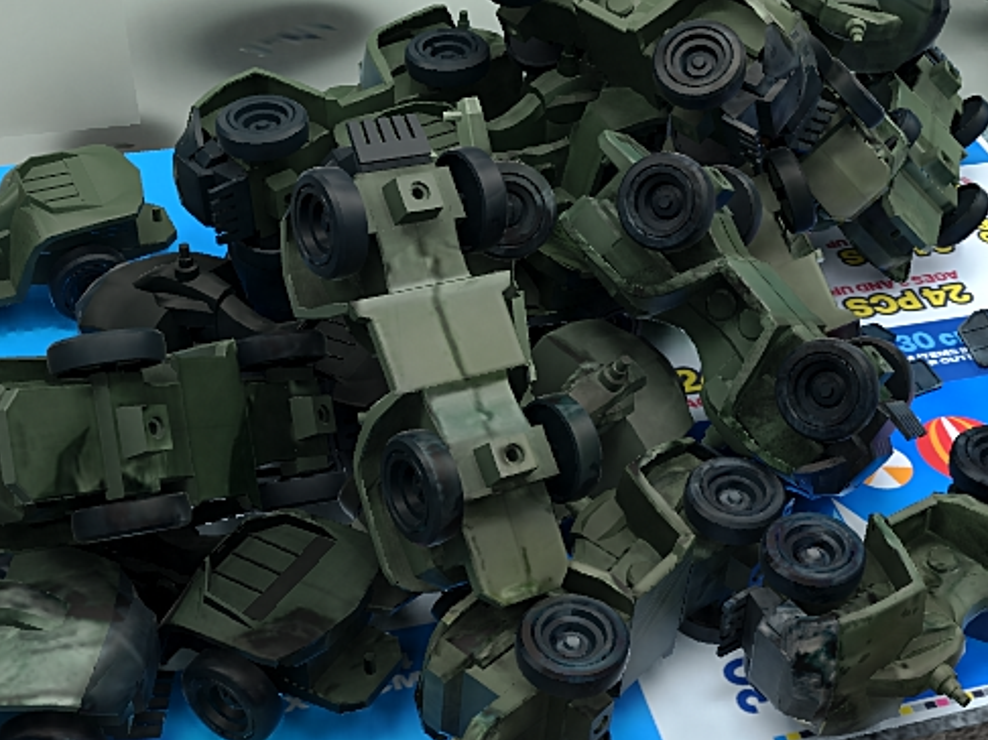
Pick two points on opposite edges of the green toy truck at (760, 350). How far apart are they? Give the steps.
Actual size ≈ 17.6 cm
Opposite edges: (612, 180), (870, 475)
Apparent size = √((870 - 612)² + (475 - 180)²) = 392 px
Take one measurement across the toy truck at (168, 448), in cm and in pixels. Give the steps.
Actual size ≈ 7.9 cm
Opposite edges: (149, 327), (181, 526)
Apparent size = √((181 - 149)² + (526 - 327)²) = 202 px
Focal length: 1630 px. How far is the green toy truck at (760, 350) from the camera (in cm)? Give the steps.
Depth = focal length · actual size / apparent size = 1630 · 17.6 / 392 = 73.2 cm
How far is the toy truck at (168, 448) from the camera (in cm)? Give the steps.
Depth = focal length · actual size / apparent size = 1630 · 7.9 / 202 = 63.7 cm
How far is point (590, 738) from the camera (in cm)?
65.0
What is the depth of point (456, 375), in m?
0.652
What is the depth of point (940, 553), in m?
0.724
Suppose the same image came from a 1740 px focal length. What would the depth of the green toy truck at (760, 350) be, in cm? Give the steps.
Depth = focal length · actual size / apparent size = 1740 · 17.6 / 392 = 78.1 cm
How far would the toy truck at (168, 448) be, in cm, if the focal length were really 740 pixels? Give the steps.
Depth = focal length · actual size / apparent size = 740 · 7.9 / 202 = 28.9 cm
